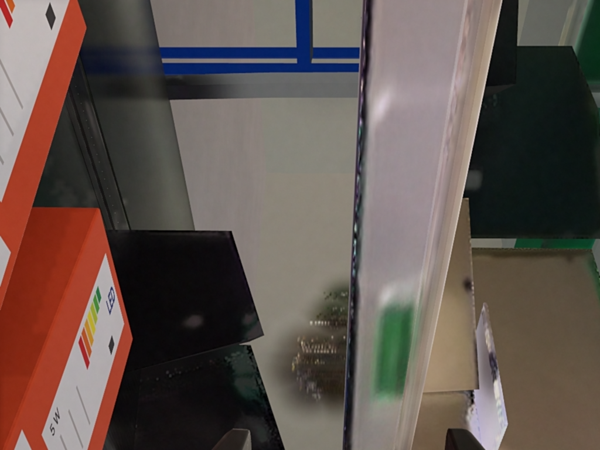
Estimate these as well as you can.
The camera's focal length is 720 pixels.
Forward distance along the approach axis, fingertips to point (53, 55)? I need it in inches. That'd be 6.9 in.
If I wanted my jaws lined up with point (108, 255), how far would I slide sideways? I need it in inches. About 4.5 in to the left.
How far the fingers are from point (86, 284)? I need it in inches. Around 9.1 in to point (86, 284).
Given the gripper's current pointing direction, how far ahead of the fingertips is point (108, 255)? I need it in inches. Something like 8.4 in.
